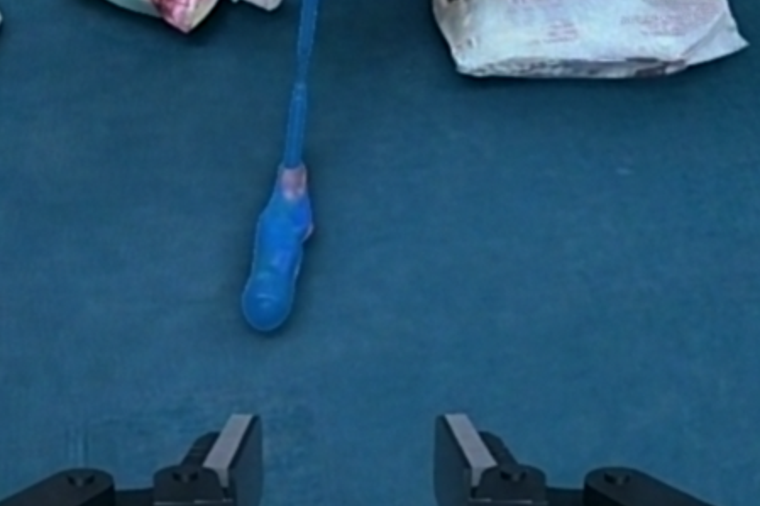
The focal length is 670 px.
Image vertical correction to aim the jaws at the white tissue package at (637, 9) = Up
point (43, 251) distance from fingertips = 18.9 cm
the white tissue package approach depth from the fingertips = 17.0 cm
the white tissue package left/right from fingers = Right by 15.6 cm
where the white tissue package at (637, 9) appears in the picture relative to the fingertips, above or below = Above
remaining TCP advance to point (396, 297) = 11.9 cm
